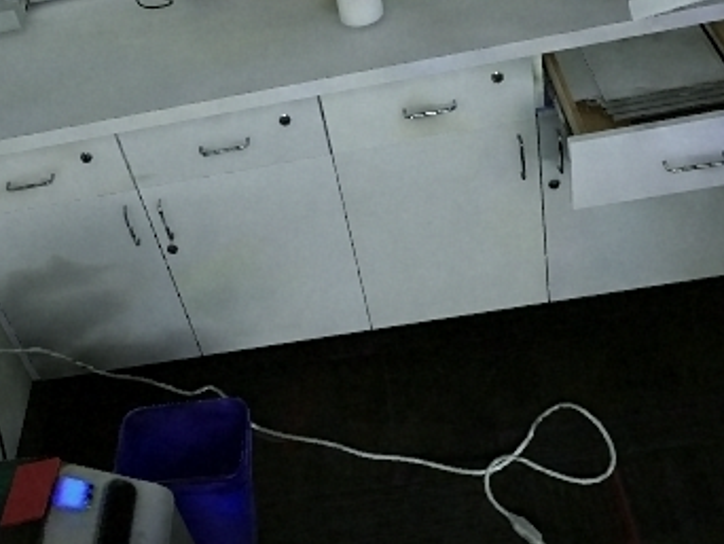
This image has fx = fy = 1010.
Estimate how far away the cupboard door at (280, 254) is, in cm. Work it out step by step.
Actual size ≈ 42.7 cm
Edges: (171, 274), (351, 241)
Size in the image = √((351 - 171)² + (274 - 241)²) = 183 px
Depth = focal length · actual size / size in the image = 1010 · 42.7 / 183 = 235.7 cm
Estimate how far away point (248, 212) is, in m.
2.249
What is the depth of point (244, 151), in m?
2.140
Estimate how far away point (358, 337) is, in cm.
262.2
